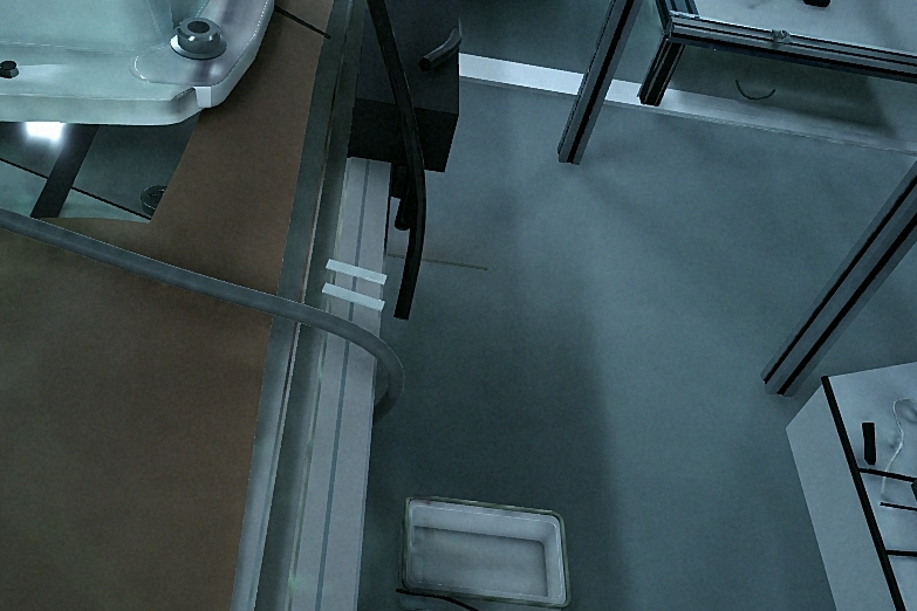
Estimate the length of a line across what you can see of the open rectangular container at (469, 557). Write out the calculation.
Physical span ≈ 19.1 cm
Endpoints: (399, 549), (569, 570)
Span in pixels = √((569 − 399)² + (570 − 549)²) = 171 px
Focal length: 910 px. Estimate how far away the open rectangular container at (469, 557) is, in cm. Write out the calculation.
Distance = focal length × physical span / span in pixels = 910 × 19.1 / 171 = 101.6 cm
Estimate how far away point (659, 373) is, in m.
1.302
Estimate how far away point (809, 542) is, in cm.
115.0
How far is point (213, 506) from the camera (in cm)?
21.8
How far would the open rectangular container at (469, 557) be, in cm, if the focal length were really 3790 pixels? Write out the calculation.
Distance = focal length × physical span / span in pixels = 3790 × 19.1 / 171 = 423.3 cm
